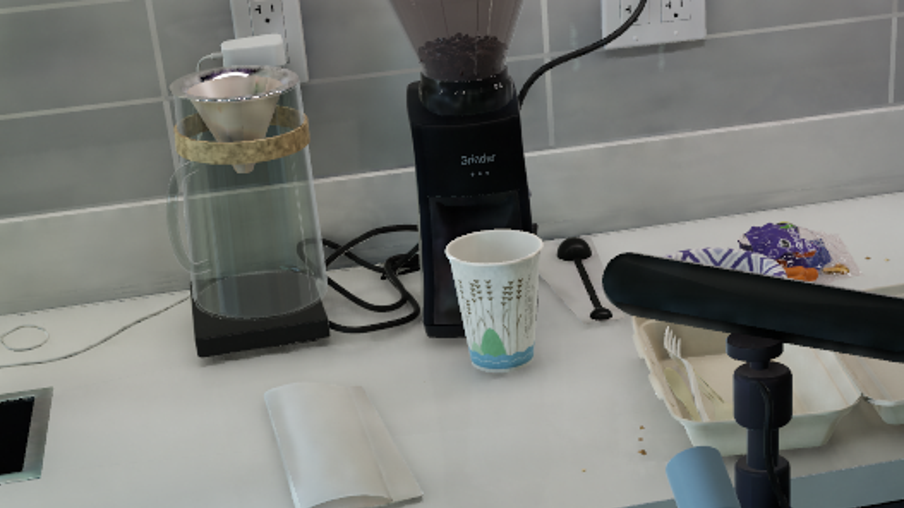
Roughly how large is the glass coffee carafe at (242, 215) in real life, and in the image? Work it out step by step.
Physical span ≈ 21.3 cm
Edge pixels: (228, 101), (255, 320)
Span in the image = √((255 − 228)² + (320 − 101)²) = 221 px
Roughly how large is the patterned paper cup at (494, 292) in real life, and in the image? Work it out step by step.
Physical span ≈ 13.4 cm
Edge pixels: (494, 229), (494, 372)
Span in the image = 372 − 229 = 143 px
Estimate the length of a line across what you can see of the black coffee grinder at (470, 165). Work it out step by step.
Physical span ≈ 10.2 cm
Edge pixels: (415, 169), (524, 163)
Span in the image = √((524 − 415)² + (169 − 163)²) = 109 px
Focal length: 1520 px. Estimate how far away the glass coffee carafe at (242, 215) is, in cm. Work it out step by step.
Distance from the camera = focal length × physical span / span in the image = 1520 × 21.3 / 221 = 146.5 cm
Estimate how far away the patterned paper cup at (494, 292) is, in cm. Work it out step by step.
Distance from the camera = focal length × physical span / span in the image = 1520 × 13.4 / 143 = 142.4 cm
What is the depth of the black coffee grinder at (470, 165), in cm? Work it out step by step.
Distance from the camera = focal length × physical span / span in the image = 1520 × 10.2 / 109 = 142.2 cm
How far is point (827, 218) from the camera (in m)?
1.726
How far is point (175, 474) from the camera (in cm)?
126.6
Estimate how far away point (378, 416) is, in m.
1.333
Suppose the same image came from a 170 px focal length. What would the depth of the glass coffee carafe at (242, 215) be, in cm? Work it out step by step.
Distance from the camera = focal length × physical span / span in the image = 170 × 21.3 / 221 = 16.4 cm
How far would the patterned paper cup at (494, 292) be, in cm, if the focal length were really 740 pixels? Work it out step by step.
Distance from the camera = focal length × physical span / span in the image = 740 × 13.4 / 143 = 69.3 cm
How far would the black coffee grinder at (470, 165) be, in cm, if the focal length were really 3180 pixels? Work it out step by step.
Distance from the camera = focal length × physical span / span in the image = 3180 × 10.2 / 109 = 297.6 cm
